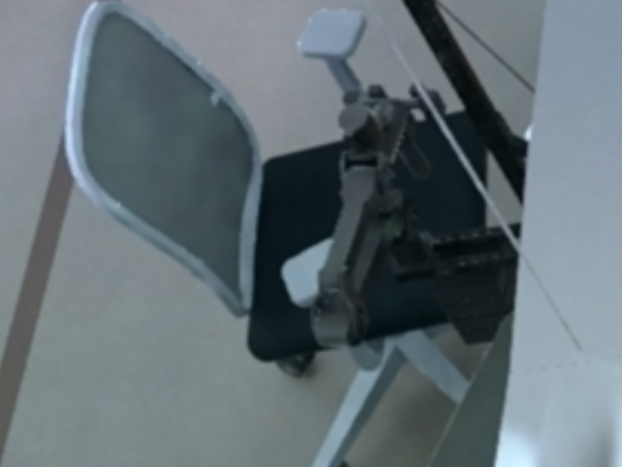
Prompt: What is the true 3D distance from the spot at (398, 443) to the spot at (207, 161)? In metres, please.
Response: about 0.8 m

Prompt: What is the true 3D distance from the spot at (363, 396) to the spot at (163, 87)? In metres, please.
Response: about 0.8 m

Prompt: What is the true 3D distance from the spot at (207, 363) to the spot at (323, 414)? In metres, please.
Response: about 0.4 m

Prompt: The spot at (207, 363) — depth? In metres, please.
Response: about 6.1 m

